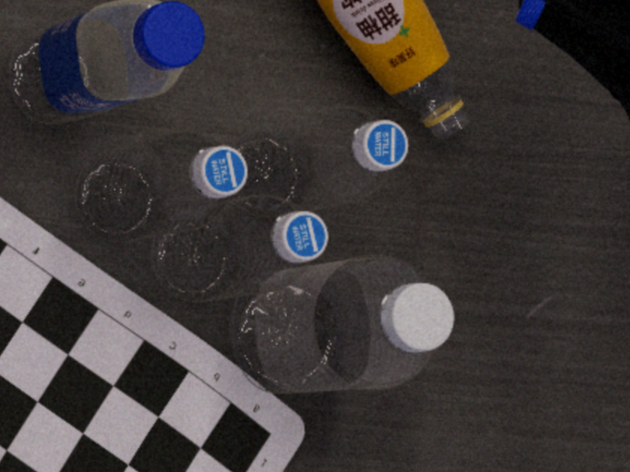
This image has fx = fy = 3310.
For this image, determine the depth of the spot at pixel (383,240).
From where the picture was taken, the spot at pixel (383,240) is about 2.2 m away.
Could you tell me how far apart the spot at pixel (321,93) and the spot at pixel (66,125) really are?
As the crow flies, the spot at pixel (321,93) to the spot at pixel (66,125) is 0.2 m.
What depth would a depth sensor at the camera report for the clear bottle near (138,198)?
Measured from the camera, the clear bottle near (138,198) is 2.0 m away.
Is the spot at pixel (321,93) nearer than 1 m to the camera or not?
no
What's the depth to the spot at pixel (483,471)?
Along the camera's viewing axis, the spot at pixel (483,471) is 2.2 m out.
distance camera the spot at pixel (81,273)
The range from the camera to the spot at pixel (81,273) is 2.1 m.
